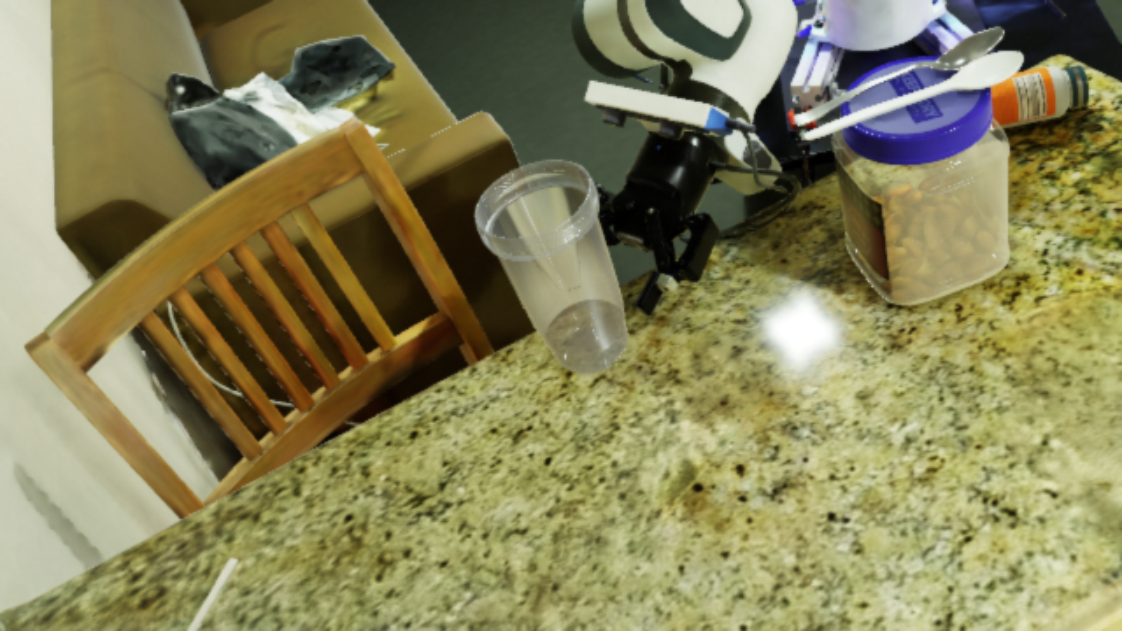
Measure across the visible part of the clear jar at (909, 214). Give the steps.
Actual size ≈ 13.4 cm
Edge pixels: (843, 220), (1007, 207)
Size in pixels = √((1007 - 843)² + (220 - 207)²) = 165 px
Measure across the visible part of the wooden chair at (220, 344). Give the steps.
Actual size ≈ 46.8 cm
Edge pixels: (87, 419), (427, 230)
Size in pixels = √((427 - 87)² + (419 - 230)²) = 389 px
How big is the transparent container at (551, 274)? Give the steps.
Actual size ≈ 19.4 cm
Edge pixels: (516, 168), (613, 361)
Size in pixels = √((613 - 516)² + (361 - 168)²) = 216 px
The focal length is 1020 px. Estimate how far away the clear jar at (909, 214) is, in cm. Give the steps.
Distance = focal length × actual size / size in pixels = 1020 × 13.4 / 165 = 82.8 cm
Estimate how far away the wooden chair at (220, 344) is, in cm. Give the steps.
Distance = focal length × actual size / size in pixels = 1020 × 46.8 / 389 = 122.7 cm
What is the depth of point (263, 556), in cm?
89.9
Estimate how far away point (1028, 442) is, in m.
0.756
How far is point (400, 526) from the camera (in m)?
0.877
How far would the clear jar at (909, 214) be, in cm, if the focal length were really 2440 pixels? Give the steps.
Distance = focal length × actual size / size in pixels = 2440 × 13.4 / 165 = 198.2 cm
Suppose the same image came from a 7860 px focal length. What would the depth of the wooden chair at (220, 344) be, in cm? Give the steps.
Distance = focal length × actual size / size in pixels = 7860 × 46.8 / 389 = 945.6 cm
